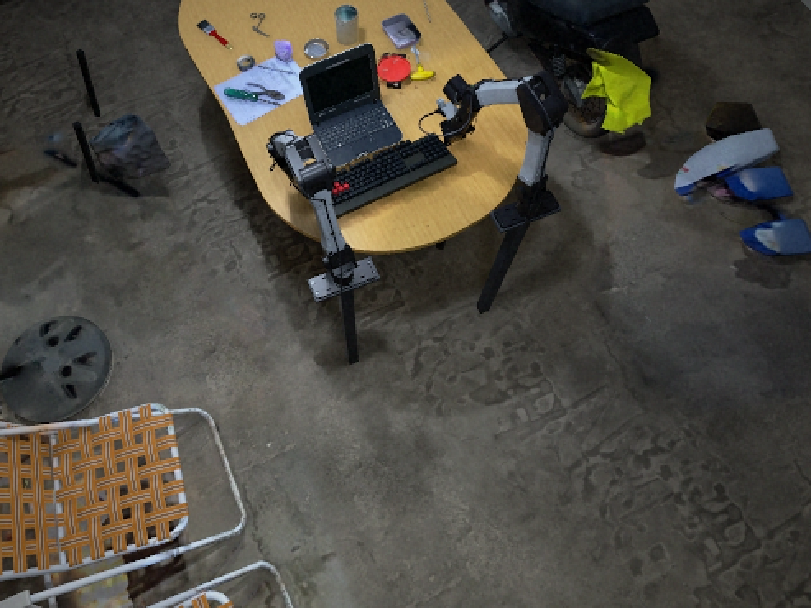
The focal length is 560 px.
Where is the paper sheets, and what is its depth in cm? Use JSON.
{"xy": [290, 81], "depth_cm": 204.7}
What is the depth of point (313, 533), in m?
2.191
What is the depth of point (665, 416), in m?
2.280
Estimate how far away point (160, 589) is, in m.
2.148
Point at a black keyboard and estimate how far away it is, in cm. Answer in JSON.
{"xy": [375, 179], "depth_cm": 180.3}
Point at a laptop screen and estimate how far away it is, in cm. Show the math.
Position in the image: (356, 55)
Endpoints: (304, 98), (376, 70)
Span in the image = √((376 − 304)² + (98 − 70)²) = 77 px
True span ≈ 26.2 cm
Distance = focal length × true span ÷ span in the image = 560 × 26.2 ÷ 77 = 190.5 cm
